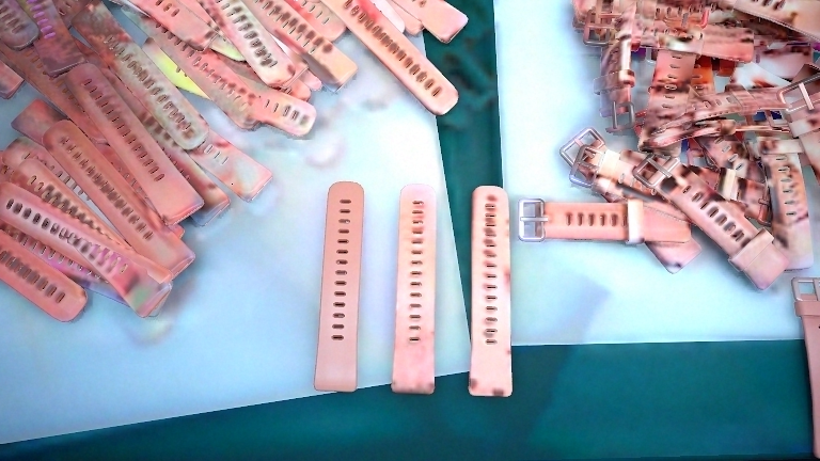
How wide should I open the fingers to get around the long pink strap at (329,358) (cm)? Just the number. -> 1.8
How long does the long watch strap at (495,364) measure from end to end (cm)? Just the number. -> 10.2
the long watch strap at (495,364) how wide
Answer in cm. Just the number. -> 1.8
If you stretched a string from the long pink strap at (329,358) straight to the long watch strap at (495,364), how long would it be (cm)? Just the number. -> 7.8
